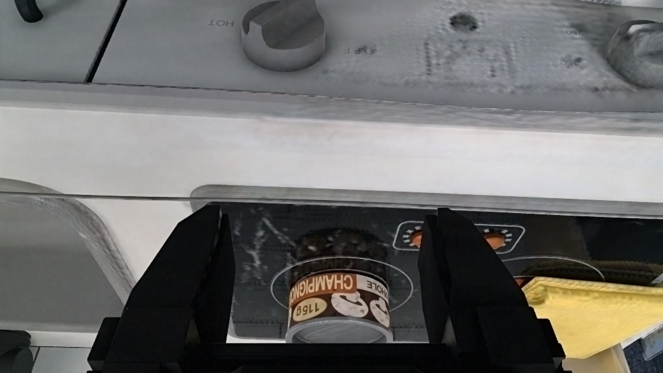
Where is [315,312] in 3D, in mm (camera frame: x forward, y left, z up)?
(290, 9, -72)

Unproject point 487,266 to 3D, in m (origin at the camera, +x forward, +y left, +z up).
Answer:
(0.115, -0.036, -0.018)

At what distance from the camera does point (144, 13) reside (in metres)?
0.257

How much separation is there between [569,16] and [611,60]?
0.042m

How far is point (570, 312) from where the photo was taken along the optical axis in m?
0.315

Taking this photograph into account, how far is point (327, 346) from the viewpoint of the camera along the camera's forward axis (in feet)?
0.354

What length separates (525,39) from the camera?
0.871ft

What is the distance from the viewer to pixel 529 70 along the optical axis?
25.0cm

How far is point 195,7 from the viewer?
0.263 meters

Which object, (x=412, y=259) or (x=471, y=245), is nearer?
(x=471, y=245)

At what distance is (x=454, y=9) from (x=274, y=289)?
198mm

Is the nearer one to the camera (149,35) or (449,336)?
(449,336)

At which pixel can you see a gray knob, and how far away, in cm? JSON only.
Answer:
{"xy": [291, 35], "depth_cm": 23.4}

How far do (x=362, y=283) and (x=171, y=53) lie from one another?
0.165 metres

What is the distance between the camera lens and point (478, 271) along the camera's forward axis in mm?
114

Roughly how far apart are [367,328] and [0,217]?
0.292 m

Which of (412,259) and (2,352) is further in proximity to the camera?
(2,352)

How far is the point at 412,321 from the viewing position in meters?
0.363
